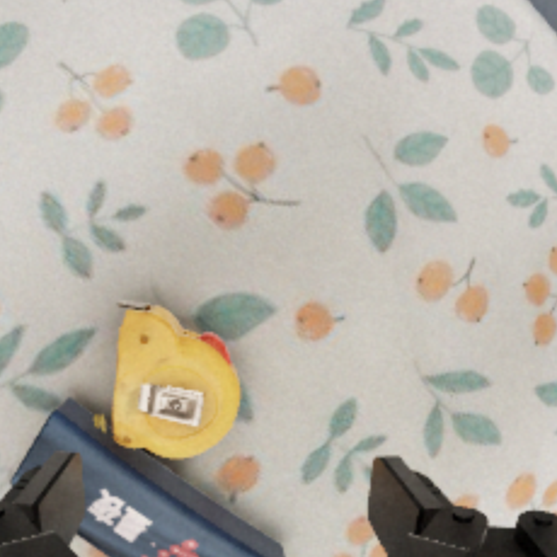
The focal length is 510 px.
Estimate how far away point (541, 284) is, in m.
0.284
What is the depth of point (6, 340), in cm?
27.7
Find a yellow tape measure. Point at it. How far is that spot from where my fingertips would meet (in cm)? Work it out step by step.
Where the fingertips would meet: at (227, 479), depth: about 14.7 cm
Yellow tape measure: at (151, 410), depth: about 24.8 cm
Ahead = object depth - fingertip depth = 24.8 - 14.7 = 10.1 cm
Right of the fingertips: about -3.9 cm
Down from the fingertips: about -0.5 cm
Total distance = sqrt(ahead^2 + right^2 + down^2) = sqrt(10.1^2 + (-3.9)^2 + (-0.5)^2) = 10.8 cm
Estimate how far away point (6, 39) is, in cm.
25.3
